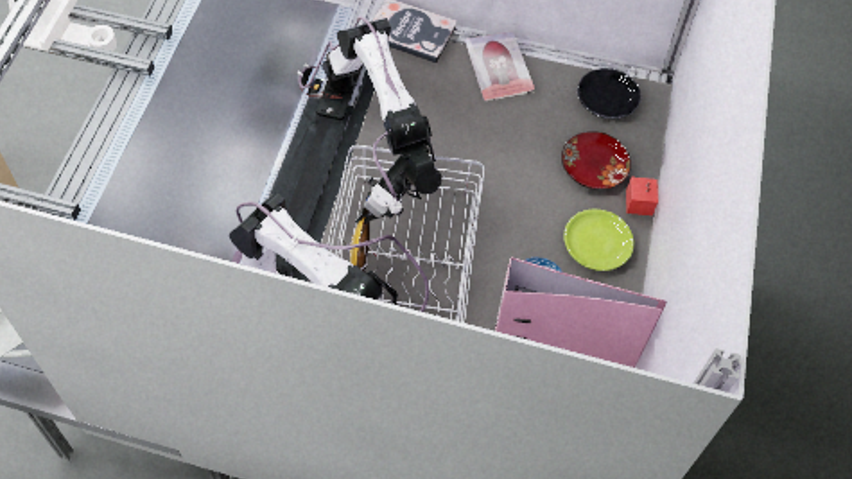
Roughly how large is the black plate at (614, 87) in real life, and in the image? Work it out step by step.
Actual size ~ 15.1 cm
Edges: (577, 94), (640, 94)
Size in the image = 640 - 577 = 63 px
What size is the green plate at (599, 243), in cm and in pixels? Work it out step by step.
Actual size ~ 14.9 cm
Edges: (565, 240), (633, 240)
Size in the image = 633 - 565 = 68 px
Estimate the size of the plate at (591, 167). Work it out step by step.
Actual size ~ 15.9 cm
Edges: (572, 136), (620, 184)
Size in the image = sqrt((620 - 572)**2 + (184 - 136)**2) = 68 px
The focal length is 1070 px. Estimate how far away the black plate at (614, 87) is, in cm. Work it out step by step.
Depth = focal length * actual size / size in the image = 1070 * 15.1 / 63 = 256.5 cm
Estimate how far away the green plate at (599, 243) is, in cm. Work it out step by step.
Depth = focal length * actual size / size in the image = 1070 * 14.9 / 68 = 234.5 cm
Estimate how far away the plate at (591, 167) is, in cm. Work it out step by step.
Depth = focal length * actual size / size in the image = 1070 * 15.9 / 68 = 250.2 cm
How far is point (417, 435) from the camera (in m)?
1.64
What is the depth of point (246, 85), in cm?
266.6
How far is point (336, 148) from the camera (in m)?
2.54
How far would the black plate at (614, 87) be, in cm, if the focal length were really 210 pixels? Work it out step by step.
Depth = focal length * actual size / size in the image = 210 * 15.1 / 63 = 50.3 cm
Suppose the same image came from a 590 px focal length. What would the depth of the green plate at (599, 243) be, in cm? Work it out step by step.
Depth = focal length * actual size / size in the image = 590 * 14.9 / 68 = 129.3 cm
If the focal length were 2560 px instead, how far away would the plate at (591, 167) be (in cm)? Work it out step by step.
Depth = focal length * actual size / size in the image = 2560 * 15.9 / 68 = 598.6 cm
